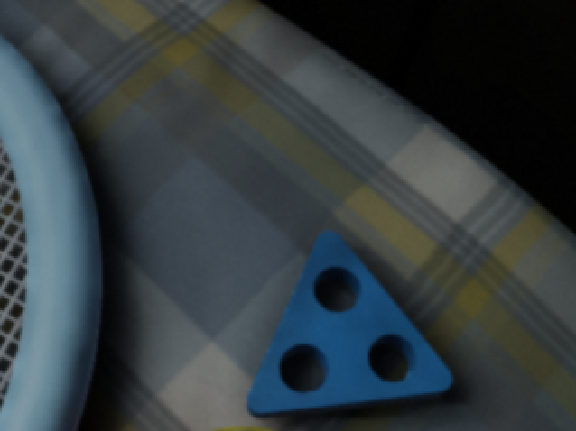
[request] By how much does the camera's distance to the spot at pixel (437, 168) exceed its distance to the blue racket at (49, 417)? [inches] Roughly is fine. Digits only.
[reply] 2
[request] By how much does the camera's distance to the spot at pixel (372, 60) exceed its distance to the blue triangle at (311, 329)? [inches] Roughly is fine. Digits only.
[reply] 27
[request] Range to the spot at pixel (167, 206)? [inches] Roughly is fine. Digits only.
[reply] 8
